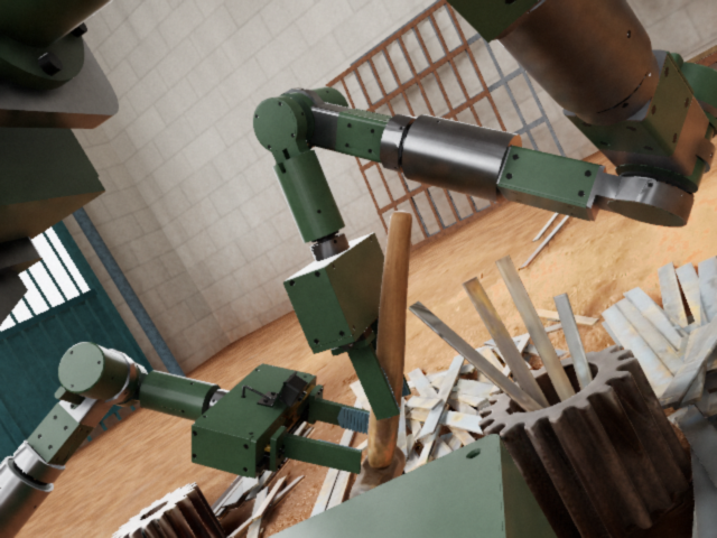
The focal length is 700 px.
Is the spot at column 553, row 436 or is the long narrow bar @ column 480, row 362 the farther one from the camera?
the long narrow bar @ column 480, row 362
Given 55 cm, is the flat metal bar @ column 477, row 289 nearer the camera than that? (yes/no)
no
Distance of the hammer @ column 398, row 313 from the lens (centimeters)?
65.2 cm
